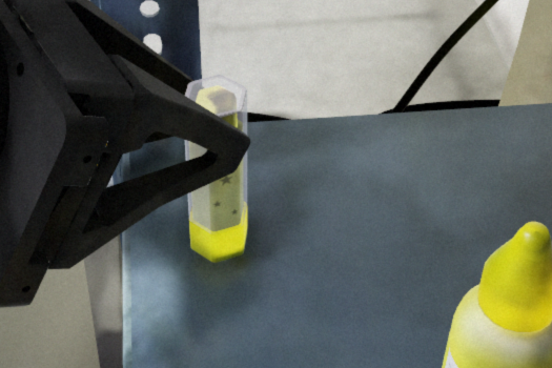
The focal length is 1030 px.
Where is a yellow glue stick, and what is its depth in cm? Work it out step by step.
Location: (228, 241)
Edges: (190, 244), (247, 232)
Apparent size = √((247 - 190)² + (244 - 232)²) = 58 px
Real size ≈ 2.2 cm
Depth = focal length · real size / apparent size = 1030 · 2.2 / 58 = 39.1 cm
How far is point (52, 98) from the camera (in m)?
0.26
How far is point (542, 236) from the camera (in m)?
0.25
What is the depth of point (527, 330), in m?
0.26
